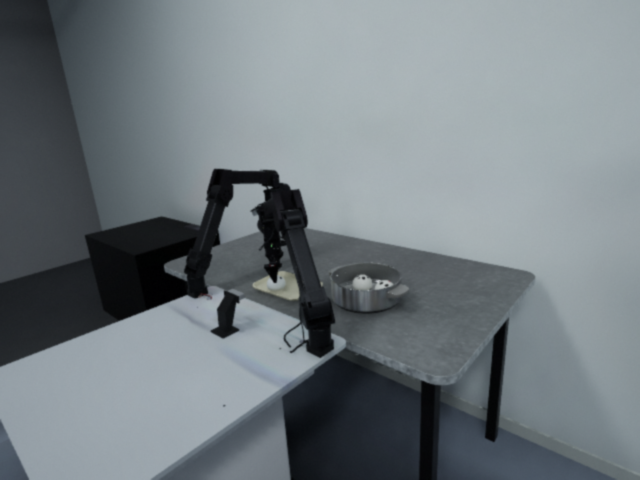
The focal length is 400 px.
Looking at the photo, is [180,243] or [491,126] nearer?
[491,126]

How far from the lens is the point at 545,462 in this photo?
157.0 cm

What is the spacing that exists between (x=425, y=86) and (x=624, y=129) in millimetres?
679

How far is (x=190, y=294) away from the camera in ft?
4.754

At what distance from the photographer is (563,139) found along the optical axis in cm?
131.1

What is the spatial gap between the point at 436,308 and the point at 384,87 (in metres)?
0.964

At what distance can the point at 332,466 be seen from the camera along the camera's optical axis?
1.611 metres

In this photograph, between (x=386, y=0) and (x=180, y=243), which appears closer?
(x=386, y=0)

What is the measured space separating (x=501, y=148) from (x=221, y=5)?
1714mm

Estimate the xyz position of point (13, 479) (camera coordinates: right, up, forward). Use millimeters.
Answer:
(-1266, -989, 1642)

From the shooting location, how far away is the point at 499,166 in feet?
4.810

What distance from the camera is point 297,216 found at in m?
1.137

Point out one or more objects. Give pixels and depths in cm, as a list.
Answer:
- silver pot [381,272]: 144.6 cm

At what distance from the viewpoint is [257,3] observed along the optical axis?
79.54 inches

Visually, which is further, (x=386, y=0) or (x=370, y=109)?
(x=370, y=109)

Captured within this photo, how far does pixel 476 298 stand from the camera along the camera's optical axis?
4.322 feet

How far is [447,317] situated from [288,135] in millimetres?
1335

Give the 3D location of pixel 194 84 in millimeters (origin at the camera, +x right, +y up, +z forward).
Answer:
(-805, 998, 2552)
